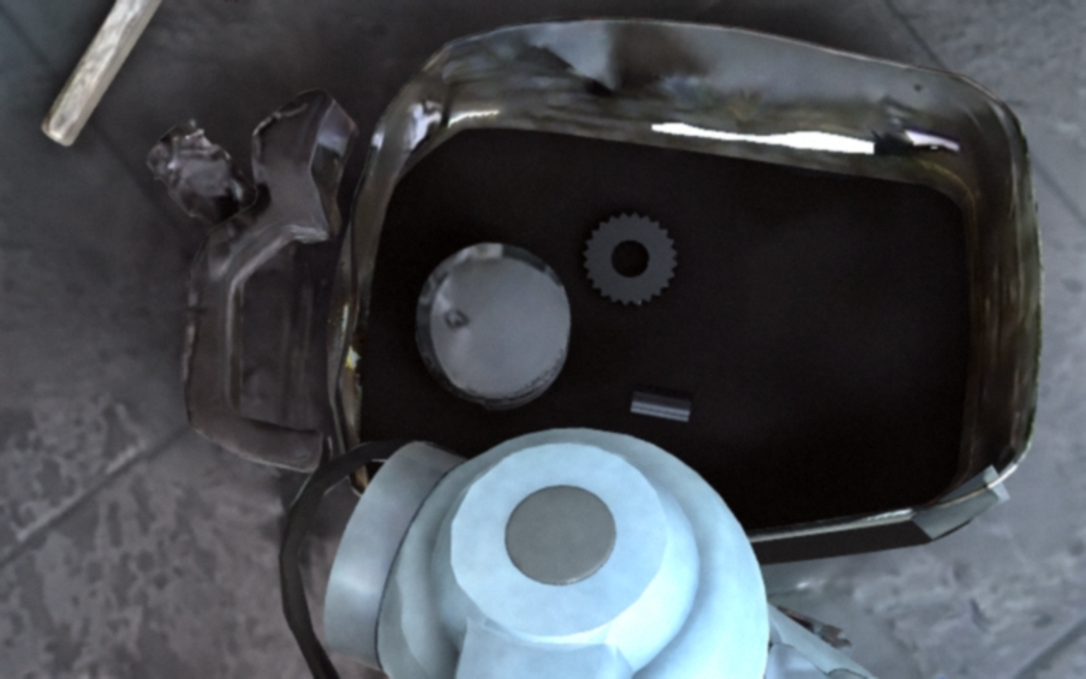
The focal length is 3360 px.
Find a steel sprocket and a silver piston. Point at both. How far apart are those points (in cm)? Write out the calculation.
Steel sprocket: at (603, 252), depth ≈ 138.3 cm
Silver piston: at (464, 304), depth ≈ 134.7 cm
Offset across the image ≈ 6.0 cm
Depth offset = 138.3 − 134.7 = 3.6 cm
Straight-line distance = √(offset across the image² + depth offset²) = √(6.0² + 3.6²) = 7.0 cm
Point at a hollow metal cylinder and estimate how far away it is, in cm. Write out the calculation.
Position in the image: (642, 395)
Edge pixels: (632, 397), (691, 407)
Size in the image = √((691 − 632)² + (407 − 397)²) = 60 px
True size ≈ 2.5 cm
Depth = focal length × true size ÷ size in the image = 3360 × 2.5 ÷ 60 = 140.0 cm
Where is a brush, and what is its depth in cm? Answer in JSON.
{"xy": [118, 21], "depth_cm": 140.3}
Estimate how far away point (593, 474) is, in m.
0.801
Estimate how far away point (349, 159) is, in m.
1.415
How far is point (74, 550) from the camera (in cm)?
138.3
